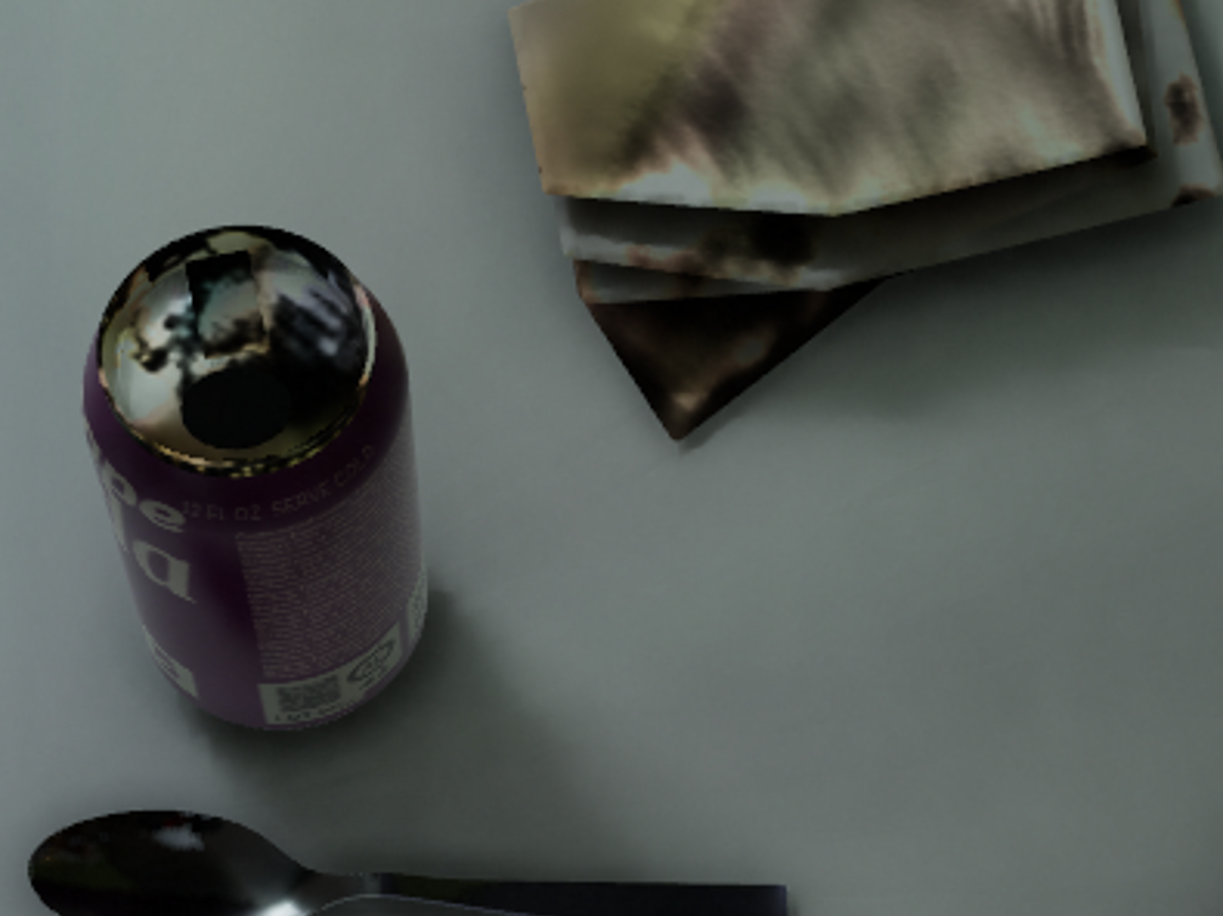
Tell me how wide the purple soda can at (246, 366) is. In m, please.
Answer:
The physical width of the purple soda can at (246, 366) comes out to 0.063 metres.
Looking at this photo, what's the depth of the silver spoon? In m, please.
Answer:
The range from the camera to the silver spoon is 0.655 metres.
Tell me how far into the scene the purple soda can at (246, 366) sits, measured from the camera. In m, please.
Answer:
From where the picture was taken, the purple soda can at (246, 366) is about 0.586 metres away.
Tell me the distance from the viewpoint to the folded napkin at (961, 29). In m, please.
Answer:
The distance from the camera to the folded napkin at (961, 29) comes out to 0.725 metres.
